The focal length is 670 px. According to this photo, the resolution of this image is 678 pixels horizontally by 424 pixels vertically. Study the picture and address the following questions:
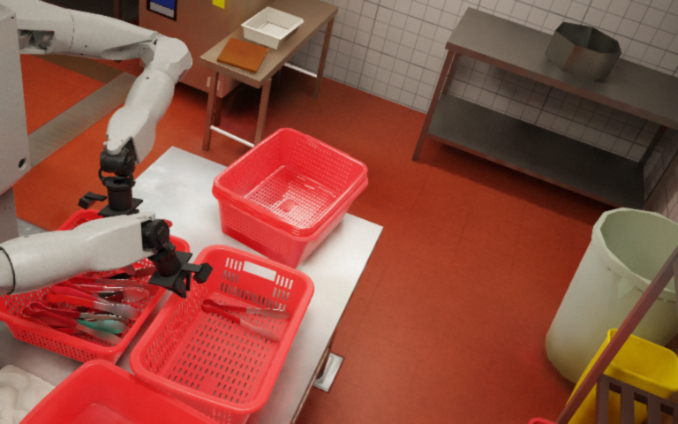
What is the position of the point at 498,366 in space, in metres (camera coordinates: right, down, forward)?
(0.707, 0.683, 2.958)

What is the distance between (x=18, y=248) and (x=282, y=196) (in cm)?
99.9

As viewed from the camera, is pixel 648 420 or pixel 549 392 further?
pixel 549 392

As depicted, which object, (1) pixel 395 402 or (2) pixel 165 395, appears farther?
(1) pixel 395 402

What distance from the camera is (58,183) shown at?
10.755ft

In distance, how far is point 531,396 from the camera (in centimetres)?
286.6

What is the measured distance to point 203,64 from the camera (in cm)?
328.9

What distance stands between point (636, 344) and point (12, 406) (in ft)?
7.079

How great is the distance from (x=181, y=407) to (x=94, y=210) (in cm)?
67.4

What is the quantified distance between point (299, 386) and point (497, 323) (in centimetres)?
170.5

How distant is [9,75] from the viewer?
4.772 feet

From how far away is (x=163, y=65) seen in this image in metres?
1.776

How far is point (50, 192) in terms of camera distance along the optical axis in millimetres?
3218

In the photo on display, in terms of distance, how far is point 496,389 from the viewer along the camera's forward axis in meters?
2.851

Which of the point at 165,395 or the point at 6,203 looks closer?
the point at 165,395

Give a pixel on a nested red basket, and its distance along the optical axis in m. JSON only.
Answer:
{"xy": [356, 171], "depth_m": 2.153}

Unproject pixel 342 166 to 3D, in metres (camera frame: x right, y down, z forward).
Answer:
(0.013, -0.148, 2.171)

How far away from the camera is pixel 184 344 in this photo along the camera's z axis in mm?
1705
